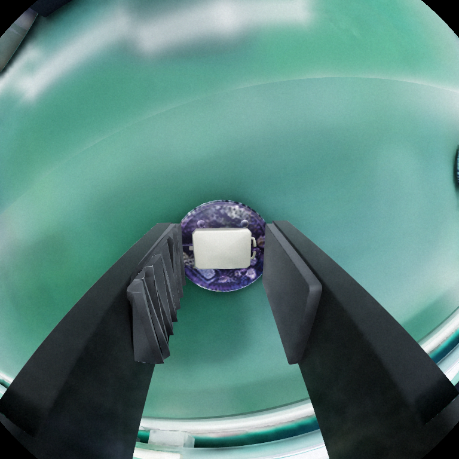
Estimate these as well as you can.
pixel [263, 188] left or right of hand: right
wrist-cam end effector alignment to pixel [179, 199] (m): 0.02 to the left, 0.02 up
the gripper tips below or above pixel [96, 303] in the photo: above
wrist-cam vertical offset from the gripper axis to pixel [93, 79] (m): 0.09 up
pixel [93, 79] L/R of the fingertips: left
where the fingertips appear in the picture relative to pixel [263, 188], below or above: below
